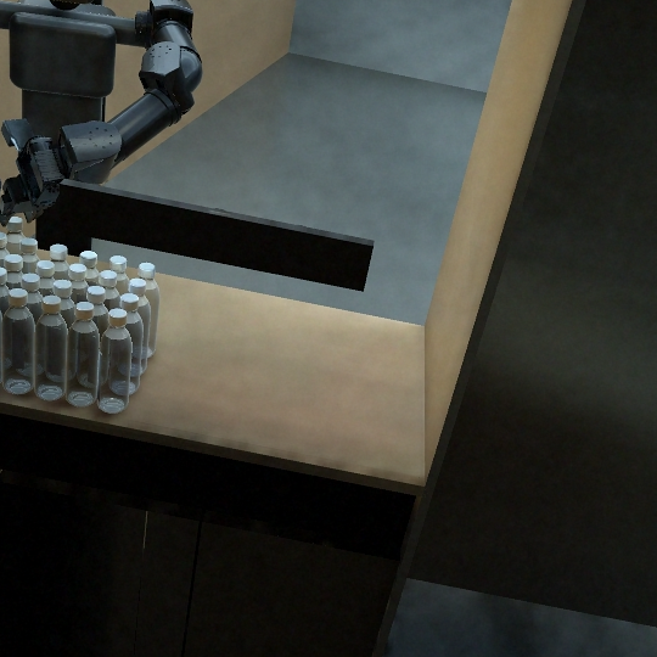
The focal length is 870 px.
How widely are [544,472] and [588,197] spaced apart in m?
0.763

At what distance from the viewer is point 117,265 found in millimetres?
1678

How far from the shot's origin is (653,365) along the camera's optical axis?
208.0 cm

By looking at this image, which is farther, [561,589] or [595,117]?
[561,589]

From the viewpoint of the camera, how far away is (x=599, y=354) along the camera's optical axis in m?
2.079

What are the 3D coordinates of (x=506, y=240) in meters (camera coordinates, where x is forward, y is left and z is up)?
(1.332, -0.273, 0.135)

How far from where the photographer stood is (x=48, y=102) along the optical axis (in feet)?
6.557

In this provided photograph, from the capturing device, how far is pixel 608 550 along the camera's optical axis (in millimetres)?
2384

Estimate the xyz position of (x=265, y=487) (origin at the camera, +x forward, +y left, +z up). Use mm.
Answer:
(1698, 122, -308)

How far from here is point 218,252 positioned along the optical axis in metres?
1.403

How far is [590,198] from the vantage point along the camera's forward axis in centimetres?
188.7

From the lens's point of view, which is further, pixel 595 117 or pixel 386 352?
pixel 386 352

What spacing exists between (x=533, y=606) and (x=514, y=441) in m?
0.584

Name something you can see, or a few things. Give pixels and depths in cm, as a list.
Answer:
- water bottle (55,347): 154.7 cm
- long black bar (198,223): 138.0 cm

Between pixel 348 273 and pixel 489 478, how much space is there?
3.587ft

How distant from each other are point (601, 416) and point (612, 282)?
374 millimetres

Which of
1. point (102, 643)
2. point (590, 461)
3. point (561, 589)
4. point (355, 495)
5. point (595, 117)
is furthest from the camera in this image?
point (561, 589)

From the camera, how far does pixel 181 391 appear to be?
5.600ft
